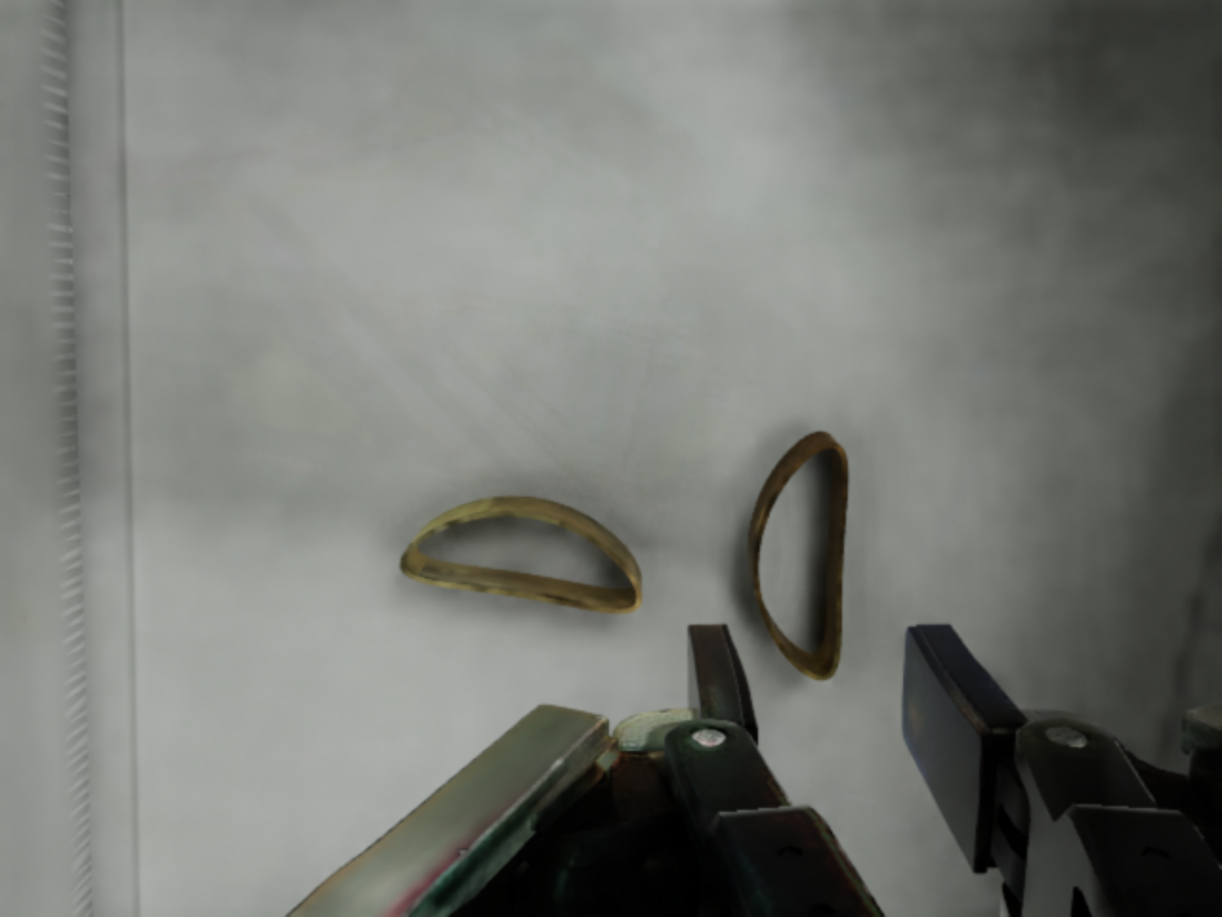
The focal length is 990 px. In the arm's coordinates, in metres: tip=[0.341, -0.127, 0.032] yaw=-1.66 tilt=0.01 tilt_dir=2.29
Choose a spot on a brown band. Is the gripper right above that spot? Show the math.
Brown band: pixel (434, 568)
Spot straight below the gripper: (772, 572)
Offset right in the image ≈ -0.075 m
Offset up in the image ≈ 0.003 m
Image right, in the arm's axes = (cos(yaw), sin(yaw)) = (cos(-1.66), sin(-1.66)) = (-0.089, -0.996)
Image up, in the arm's axes = (-sin(yaw), cos(yaw)) = (0.996, -0.089)
Move = offset right × image right + offset up × image up = -0.075 × (-0.089, -0.996) + 0.003 × (0.996, -0.089) = (0.010, 0.074) m
Target = tip + move = (0.341, -0.127) + (0.010, 0.074) = (0.351, -0.053) m
Distance to move = √(0.010² + 0.074²) = 0.075 m
Lined up (within 0.02 m)? 0.075 ≥ 0.02, so no
